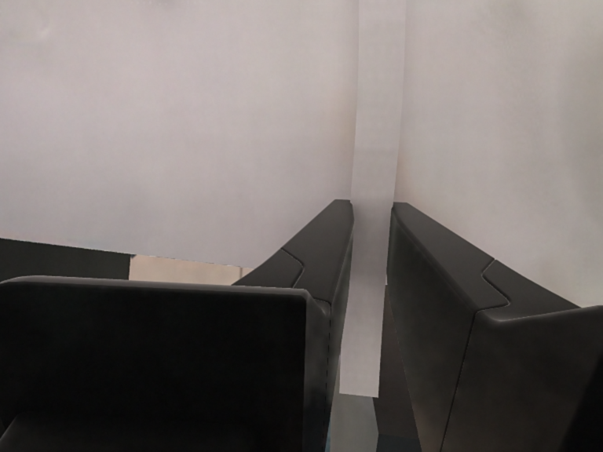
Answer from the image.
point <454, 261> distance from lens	7 centimetres
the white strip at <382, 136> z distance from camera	10 centimetres
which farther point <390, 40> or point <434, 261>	point <390, 40>
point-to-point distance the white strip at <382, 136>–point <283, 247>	4 centimetres
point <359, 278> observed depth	11 centimetres
